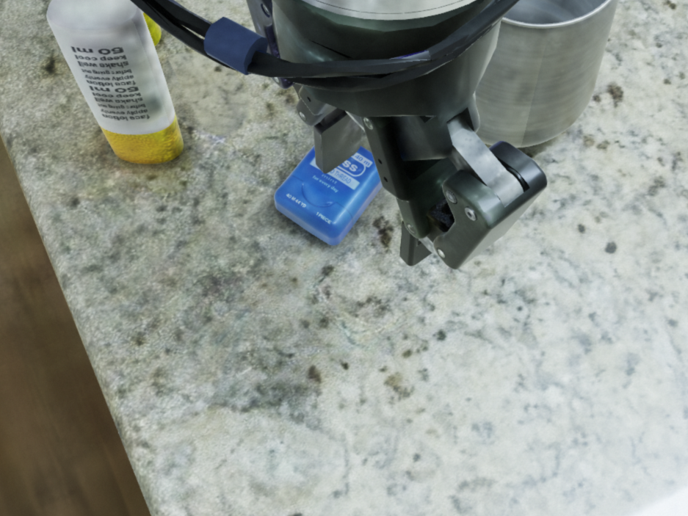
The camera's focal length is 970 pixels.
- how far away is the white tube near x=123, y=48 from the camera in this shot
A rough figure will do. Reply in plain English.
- The image puts the white tube near x=123, y=48 at a depth of 42 cm.
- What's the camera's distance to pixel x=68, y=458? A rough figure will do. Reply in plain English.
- The distance between the lens and pixel x=68, y=458 is 131 cm.
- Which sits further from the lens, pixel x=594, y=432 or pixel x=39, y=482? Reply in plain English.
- Of pixel x=39, y=482 and pixel x=594, y=432, the one with the larger depth is pixel x=39, y=482.
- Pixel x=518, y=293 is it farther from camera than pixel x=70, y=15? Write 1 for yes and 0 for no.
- 1
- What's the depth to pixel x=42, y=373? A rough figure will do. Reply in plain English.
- The z-distance from the camera to pixel x=42, y=373 is 136 cm.
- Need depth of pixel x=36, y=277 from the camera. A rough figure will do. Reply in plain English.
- Pixel x=36, y=277 is at a depth of 142 cm.
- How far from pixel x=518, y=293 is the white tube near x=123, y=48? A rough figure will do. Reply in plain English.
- The distance separating the white tube near x=123, y=48 and pixel x=518, y=293 is roughly 22 cm.
